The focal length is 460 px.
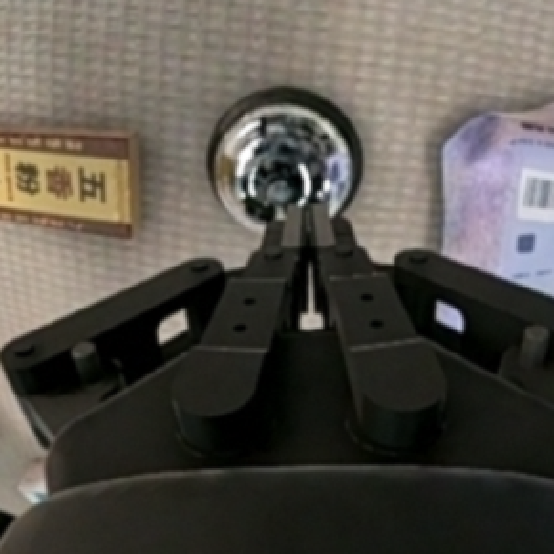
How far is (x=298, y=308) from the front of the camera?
0.122m

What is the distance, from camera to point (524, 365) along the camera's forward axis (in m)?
0.079

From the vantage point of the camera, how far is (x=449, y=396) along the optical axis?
6.8 centimetres

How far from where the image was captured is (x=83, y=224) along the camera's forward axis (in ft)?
0.779

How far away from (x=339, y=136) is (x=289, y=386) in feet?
0.530

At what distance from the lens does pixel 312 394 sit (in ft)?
0.239

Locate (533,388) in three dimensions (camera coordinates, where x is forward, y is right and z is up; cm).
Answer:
(7.4, 4.6, -2.3)

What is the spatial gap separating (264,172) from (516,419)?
15.9 centimetres

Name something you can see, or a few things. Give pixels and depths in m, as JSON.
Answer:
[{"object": "silver service bell", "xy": [243, 169], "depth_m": 0.200}]

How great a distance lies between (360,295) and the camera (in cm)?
8.7

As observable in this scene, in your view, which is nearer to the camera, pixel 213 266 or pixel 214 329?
pixel 214 329

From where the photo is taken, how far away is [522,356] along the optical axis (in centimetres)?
7.9

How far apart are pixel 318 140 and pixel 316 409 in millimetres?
155

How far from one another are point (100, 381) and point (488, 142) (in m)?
0.193

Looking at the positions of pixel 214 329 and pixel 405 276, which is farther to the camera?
pixel 405 276

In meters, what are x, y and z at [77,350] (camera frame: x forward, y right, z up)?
(0.083, -0.039, -0.016)

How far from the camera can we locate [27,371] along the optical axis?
0.078m
